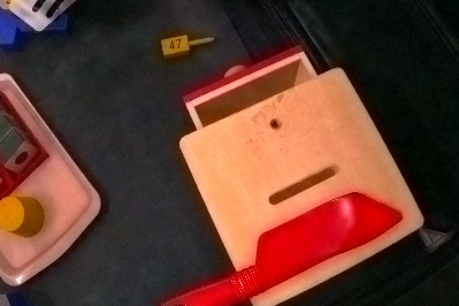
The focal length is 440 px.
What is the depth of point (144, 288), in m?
0.409
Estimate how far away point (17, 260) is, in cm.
41.6
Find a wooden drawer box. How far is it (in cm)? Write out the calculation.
Position in the image: (253, 135)
Endpoints: (216, 227), (386, 145)
Size in pixels = sqrt((386 - 216)^2 + (227 - 145)^2) = 189 px
Real size: about 14.9 cm
Distance = focal length * real size / size in pixels = 440 * 14.9 / 189 = 34.7 cm
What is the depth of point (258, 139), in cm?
34.1
